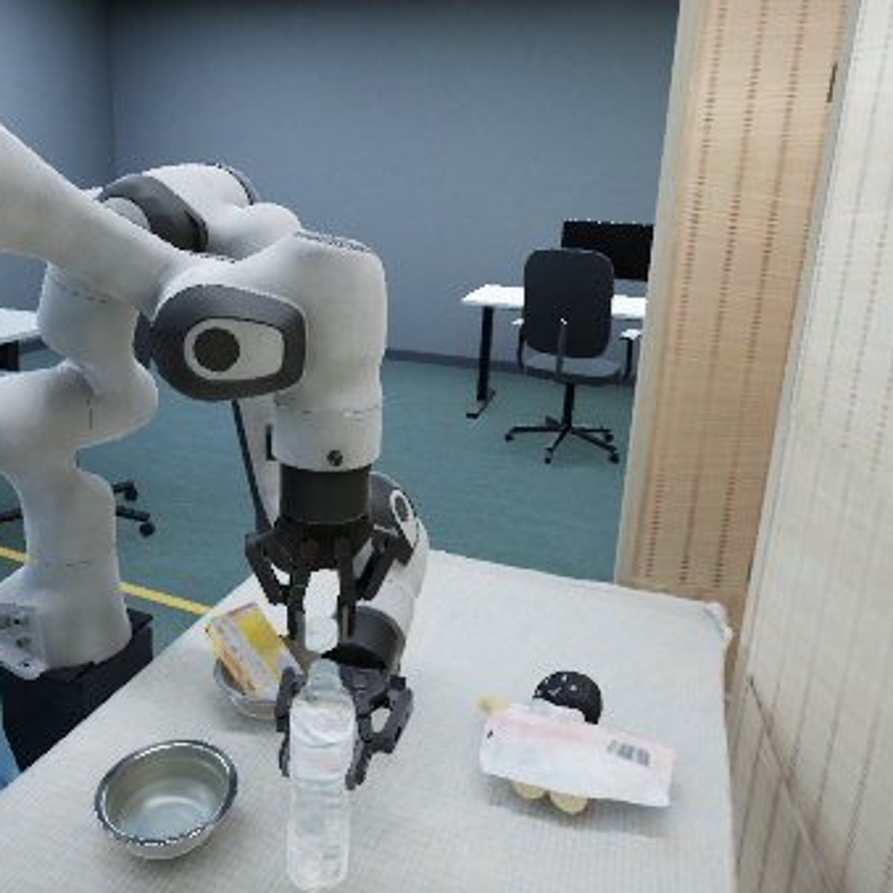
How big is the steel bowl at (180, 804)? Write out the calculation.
True span: about 13.0 cm
Opposite edges: (120, 839), (214, 745)
Span in the image = sqrt((214 - 120)^2 + (839 - 745)^2) = 133 px
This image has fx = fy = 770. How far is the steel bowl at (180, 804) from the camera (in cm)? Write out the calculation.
Distance from the camera = focal length * true span / span in the image = 770 * 13.0 / 133 = 75.3 cm
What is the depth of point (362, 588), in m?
0.67
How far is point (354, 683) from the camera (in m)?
0.77
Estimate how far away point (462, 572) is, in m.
1.31
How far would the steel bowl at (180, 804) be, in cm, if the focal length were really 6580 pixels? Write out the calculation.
Distance from the camera = focal length * true span / span in the image = 6580 * 13.0 / 133 = 643.2 cm
